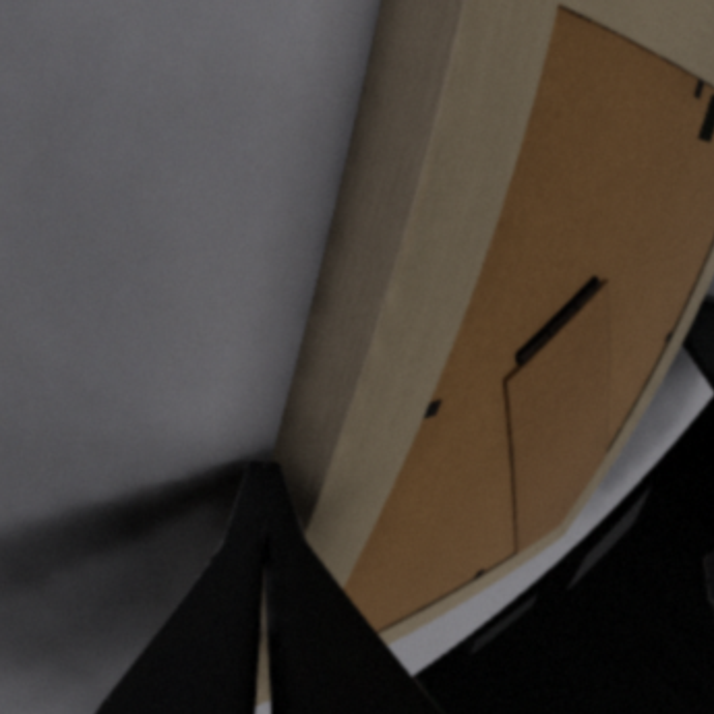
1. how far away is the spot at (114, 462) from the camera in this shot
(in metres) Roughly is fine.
About 0.10 metres.
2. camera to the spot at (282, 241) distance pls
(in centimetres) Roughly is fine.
About 10 centimetres.
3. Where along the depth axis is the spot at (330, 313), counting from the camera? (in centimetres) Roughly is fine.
About 11 centimetres.
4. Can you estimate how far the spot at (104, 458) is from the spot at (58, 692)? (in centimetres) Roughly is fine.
About 11 centimetres.
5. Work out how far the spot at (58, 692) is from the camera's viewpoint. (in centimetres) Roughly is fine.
About 15 centimetres.
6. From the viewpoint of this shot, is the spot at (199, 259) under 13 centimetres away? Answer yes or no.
Yes.
